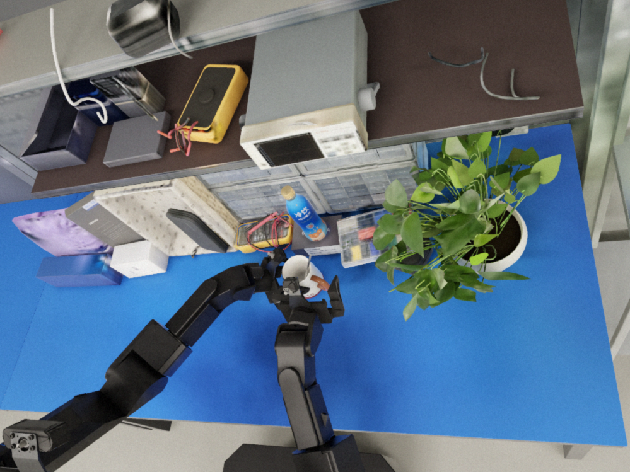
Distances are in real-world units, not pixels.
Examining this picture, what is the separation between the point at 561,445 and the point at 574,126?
1.017 m

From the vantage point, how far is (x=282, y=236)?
1391 mm

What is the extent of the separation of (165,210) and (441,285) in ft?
2.830

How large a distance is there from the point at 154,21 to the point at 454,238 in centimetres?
67.7

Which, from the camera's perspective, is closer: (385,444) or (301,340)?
(301,340)

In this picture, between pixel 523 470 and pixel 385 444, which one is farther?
pixel 385 444

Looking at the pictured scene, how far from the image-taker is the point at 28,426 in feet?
2.363

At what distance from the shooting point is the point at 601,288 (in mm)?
1671

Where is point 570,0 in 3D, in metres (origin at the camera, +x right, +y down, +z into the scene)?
(0.500, -0.461, 0.984)

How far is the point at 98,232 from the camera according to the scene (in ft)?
4.828

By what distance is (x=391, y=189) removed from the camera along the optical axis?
105.2 cm

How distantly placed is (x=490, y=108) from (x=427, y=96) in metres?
0.113

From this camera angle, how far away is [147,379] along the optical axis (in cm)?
109.2

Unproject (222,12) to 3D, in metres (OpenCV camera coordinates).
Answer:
(-0.157, -0.379, 0.854)

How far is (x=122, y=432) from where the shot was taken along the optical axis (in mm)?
2212

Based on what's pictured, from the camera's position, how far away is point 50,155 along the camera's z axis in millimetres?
1147

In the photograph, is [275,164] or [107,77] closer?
[275,164]
